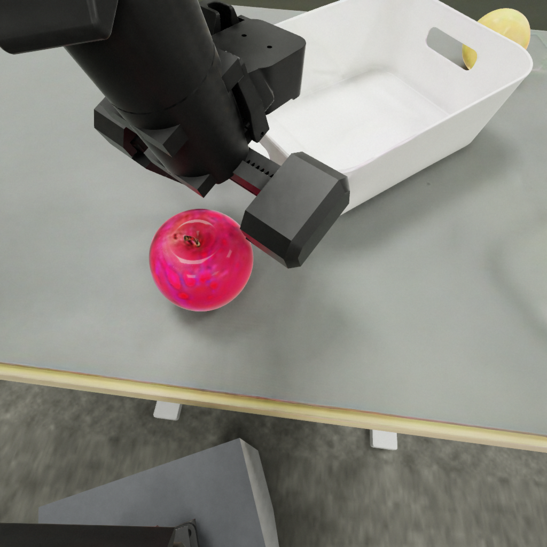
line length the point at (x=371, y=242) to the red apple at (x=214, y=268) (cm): 17.2
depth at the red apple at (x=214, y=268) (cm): 23.7
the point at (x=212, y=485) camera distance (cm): 23.4
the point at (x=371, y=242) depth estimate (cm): 33.3
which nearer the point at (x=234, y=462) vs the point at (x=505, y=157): point at (x=234, y=462)
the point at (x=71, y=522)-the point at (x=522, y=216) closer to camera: point at (x=71, y=522)
